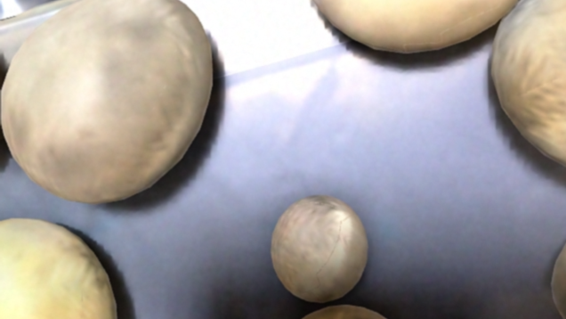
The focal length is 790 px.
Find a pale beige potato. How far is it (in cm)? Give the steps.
Pixel: (118, 60)
Opposite edges: (6, 139), (211, 54)
Size in the image = sqrt((211 - 6)**2 + (139 - 54)**2) = 222 px
Actual size ~ 4.0 cm
Distance = focal length * actual size / size in the image = 790 * 4.0 / 222 = 14.2 cm
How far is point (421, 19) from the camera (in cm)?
14.1
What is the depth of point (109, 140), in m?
0.138
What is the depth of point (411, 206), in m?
0.172
